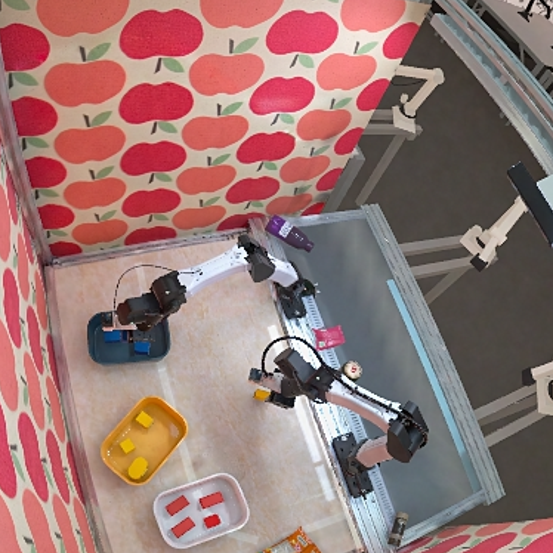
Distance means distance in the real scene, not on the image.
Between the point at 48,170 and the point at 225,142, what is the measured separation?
0.500 meters

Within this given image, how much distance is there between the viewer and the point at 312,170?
60.25 inches

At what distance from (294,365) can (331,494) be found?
1.559 ft

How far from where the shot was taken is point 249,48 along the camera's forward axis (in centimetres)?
99.3

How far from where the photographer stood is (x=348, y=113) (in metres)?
1.325

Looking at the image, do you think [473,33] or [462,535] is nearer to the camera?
[473,33]

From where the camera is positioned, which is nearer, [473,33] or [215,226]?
[473,33]

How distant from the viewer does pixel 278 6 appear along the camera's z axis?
0.911 meters

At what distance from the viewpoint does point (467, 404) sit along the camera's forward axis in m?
1.520

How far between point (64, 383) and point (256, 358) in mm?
600

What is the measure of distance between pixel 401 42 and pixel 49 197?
107.3cm

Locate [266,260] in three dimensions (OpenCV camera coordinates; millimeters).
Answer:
(-24, -39, 1167)

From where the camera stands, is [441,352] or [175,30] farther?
[441,352]

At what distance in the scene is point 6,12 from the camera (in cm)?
69.5

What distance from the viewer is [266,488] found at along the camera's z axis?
1.228 metres

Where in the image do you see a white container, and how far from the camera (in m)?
(229, 519), 1.157 m

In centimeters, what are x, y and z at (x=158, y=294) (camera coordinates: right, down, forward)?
(-27.9, 4.3, 107.0)

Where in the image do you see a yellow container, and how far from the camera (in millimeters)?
(160, 432), 1235 millimeters

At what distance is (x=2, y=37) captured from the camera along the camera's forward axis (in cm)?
73.9
